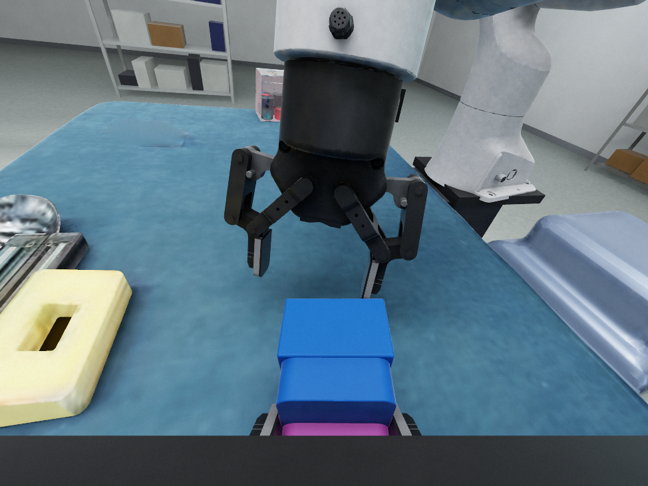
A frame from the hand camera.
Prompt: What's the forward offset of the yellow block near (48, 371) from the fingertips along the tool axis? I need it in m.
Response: The yellow block near (48, 371) is 0.017 meters ahead.

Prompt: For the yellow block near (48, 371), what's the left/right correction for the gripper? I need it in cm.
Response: About 19.4 centimeters to the left.

